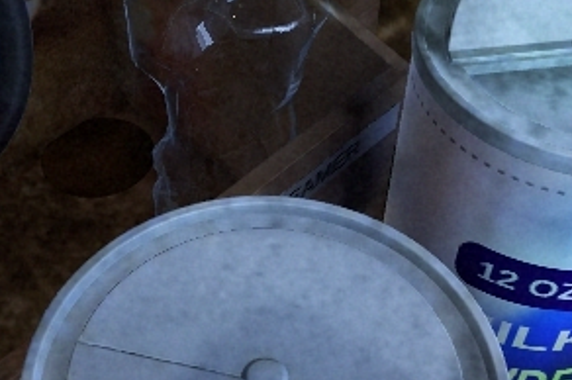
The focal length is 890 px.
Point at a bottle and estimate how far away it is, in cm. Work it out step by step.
Position in the image: (239, 59)
Edge pixels: (129, 35), (327, 4)
Size in pixels = √((327 - 129)² + (35 - 4)²) = 200 px
Actual size ≈ 6.0 cm
Depth = focal length · actual size / size in pixels = 890 · 6.0 / 200 = 26.7 cm
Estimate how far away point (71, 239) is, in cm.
39.3
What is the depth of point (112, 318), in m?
0.150
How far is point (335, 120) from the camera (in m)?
0.287
